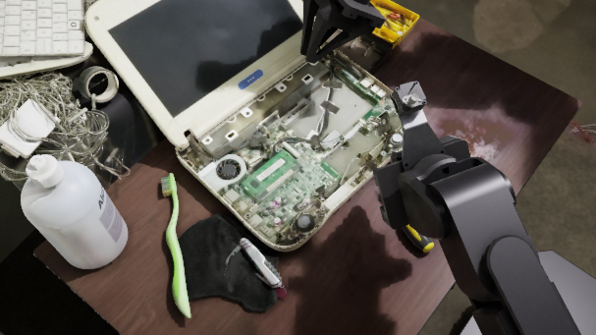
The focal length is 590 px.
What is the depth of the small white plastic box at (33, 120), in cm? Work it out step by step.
Actual span ≈ 4.1 cm
Edges: (20, 107), (48, 135)
Span in the image = sqrt((48 - 20)^2 + (135 - 107)^2) = 40 px
Depth = focal length * actual span / span in the image = 590 * 4.1 / 40 = 60.5 cm
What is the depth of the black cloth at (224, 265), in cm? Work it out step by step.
Actual span ≈ 10.4 cm
Edges: (184, 272), (277, 256)
Span in the image = sqrt((277 - 184)^2 + (272 - 256)^2) = 94 px
Depth = focal length * actual span / span in the image = 590 * 10.4 / 94 = 65.3 cm
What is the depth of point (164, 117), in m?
0.716
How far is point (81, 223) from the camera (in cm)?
58.7
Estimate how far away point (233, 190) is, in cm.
71.7
